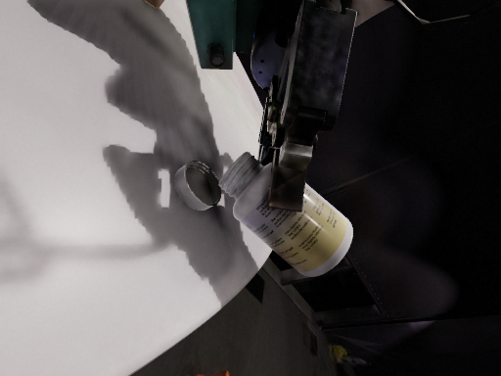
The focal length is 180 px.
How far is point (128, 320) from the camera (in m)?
0.076
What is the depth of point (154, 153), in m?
0.126
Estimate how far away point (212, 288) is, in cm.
11.9
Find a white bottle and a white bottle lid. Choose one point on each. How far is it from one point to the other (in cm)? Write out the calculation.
White bottle: pixel (320, 236), depth ~ 11.1 cm
White bottle lid: pixel (203, 184), depth ~ 15.4 cm
Gap across the image ~ 9.2 cm
Depth gap = 15.4 - 11.1 = 4.3 cm
Total distance = sqrt(gap across the image**2 + depth gap**2) = sqrt(9.2**2 + 4.3**2) = 10.2 cm
